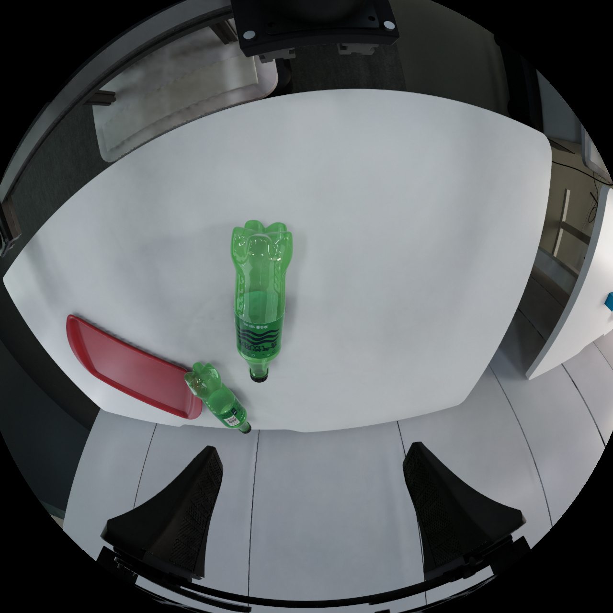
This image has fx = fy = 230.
To point right at the green bottle located at (256, 322), I need to shift 0.058 m left and 0.022 m up.
Between the surface at (104, 308) and the surface at (400, 127), the closer to the fingers is the surface at (400, 127).
Relative to the gripper's fingertips, the surface at (85, 224) is positioned 0.341 m left, 0.168 m up and 0.168 m forward.
In the gripper's forward direction, the gap from the tips to the green bottle located at (256, 322) measures 0.158 m.
